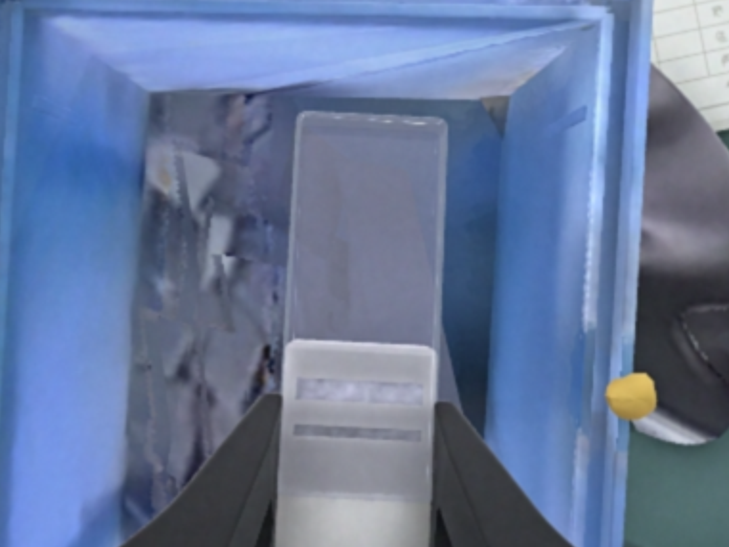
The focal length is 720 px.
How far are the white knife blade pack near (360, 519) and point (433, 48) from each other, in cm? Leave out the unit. 8.8
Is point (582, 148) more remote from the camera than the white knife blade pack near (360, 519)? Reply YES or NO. YES
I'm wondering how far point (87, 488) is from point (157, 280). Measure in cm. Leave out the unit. 5.4
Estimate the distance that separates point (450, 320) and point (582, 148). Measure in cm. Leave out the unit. 7.5
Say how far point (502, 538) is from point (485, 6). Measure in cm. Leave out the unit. 8.7
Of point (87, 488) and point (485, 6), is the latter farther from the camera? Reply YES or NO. NO
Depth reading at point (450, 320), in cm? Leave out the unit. 19.2
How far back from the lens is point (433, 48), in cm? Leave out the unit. 14.0
